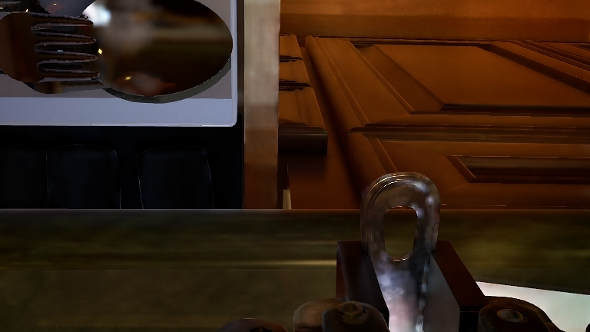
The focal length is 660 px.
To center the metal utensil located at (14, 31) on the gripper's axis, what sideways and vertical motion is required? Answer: 164mm to the left / 46mm up
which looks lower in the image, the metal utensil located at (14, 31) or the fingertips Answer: the fingertips
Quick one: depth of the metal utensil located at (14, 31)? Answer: 345mm
